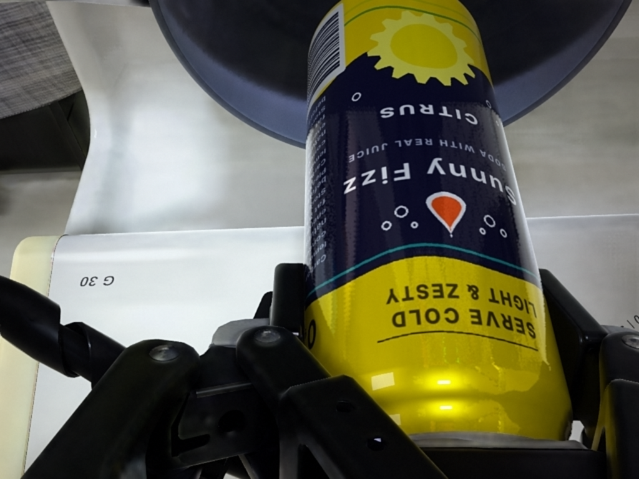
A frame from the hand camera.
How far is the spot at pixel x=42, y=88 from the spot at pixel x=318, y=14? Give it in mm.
Approx. 389mm
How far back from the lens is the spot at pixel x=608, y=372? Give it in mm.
Approx. 113mm
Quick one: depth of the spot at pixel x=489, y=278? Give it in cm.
Approx. 12.6cm
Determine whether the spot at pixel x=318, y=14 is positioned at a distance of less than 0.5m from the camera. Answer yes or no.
Yes
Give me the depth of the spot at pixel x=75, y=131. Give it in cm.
Approx. 67.6cm
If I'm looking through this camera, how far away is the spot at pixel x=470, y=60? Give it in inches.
Approx. 6.9in
